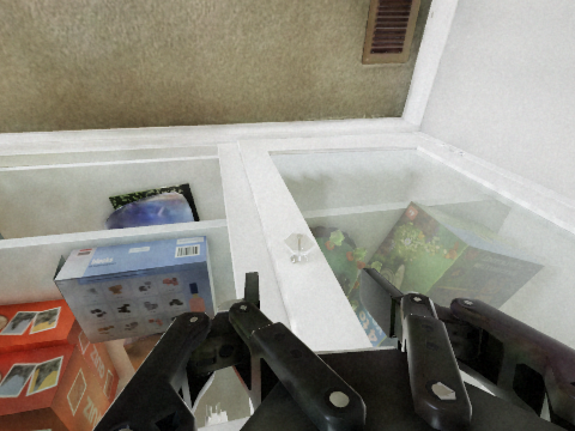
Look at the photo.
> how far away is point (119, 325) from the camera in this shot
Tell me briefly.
Point (119, 325) lies at roughly 40.7 centimeters from the camera.
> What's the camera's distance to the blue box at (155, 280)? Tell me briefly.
Seen from the camera, the blue box at (155, 280) lies at a depth of 38.0 centimeters.
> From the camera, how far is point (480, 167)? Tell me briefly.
From where the picture was taken, point (480, 167) is about 61.1 centimeters away.
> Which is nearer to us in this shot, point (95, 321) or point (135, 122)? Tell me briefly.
Of point (95, 321) and point (135, 122), the one in front from the camera's view is point (95, 321).
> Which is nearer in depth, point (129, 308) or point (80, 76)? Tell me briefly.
Of point (129, 308) and point (80, 76), nearest the camera position is point (129, 308).
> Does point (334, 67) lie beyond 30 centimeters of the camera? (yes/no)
yes
